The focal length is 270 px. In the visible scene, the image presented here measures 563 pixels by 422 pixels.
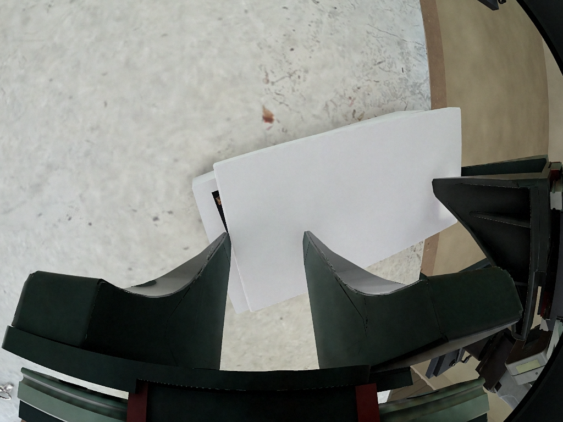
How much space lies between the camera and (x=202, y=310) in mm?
90

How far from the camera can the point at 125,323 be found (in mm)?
41

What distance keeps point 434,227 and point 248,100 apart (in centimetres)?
16.8

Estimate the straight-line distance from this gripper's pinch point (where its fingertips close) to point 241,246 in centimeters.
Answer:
1.7

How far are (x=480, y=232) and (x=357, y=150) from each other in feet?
0.319

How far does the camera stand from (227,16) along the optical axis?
159 mm

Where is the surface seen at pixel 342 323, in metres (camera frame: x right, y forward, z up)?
(0.019, 0.078, -0.034)

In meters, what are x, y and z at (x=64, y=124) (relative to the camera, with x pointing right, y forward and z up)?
(-0.151, 0.142, 0.060)

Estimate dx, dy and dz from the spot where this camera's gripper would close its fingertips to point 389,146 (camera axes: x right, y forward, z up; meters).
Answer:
(0.075, 0.013, 0.049)

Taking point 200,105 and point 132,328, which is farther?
point 200,105

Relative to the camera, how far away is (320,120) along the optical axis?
0.201m

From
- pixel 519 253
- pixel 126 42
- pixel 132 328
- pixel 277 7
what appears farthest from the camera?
pixel 277 7

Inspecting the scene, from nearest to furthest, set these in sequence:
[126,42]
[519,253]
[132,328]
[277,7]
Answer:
1. [132,328]
2. [519,253]
3. [126,42]
4. [277,7]

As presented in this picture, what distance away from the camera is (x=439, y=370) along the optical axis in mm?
367

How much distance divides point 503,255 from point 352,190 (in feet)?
0.354

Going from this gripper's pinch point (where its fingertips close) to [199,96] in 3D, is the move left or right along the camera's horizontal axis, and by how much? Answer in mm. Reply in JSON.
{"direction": "left", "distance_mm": 47}

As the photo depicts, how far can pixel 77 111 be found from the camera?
0.143 m

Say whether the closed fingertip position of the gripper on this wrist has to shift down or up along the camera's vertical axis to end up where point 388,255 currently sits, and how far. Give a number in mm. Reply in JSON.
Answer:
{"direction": "down", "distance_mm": 22}

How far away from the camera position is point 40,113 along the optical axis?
0.133 m

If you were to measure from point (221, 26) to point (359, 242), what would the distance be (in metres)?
0.177

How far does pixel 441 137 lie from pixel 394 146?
4.6cm

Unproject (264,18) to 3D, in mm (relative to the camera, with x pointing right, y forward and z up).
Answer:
(-13, 167, 141)

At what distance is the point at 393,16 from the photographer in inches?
7.69

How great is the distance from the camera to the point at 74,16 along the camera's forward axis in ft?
0.397

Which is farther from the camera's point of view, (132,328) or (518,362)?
(518,362)
